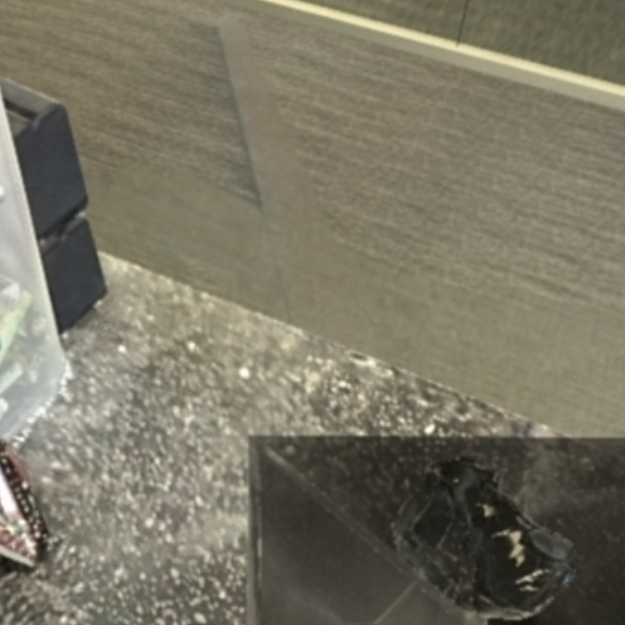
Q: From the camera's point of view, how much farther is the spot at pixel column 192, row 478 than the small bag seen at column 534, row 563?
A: 19.7 cm
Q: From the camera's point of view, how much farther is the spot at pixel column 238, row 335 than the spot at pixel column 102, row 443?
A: 5.4 cm
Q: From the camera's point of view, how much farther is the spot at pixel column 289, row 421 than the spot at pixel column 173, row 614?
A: 7.3 cm
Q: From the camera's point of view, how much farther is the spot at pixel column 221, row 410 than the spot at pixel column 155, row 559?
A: 5.8 cm
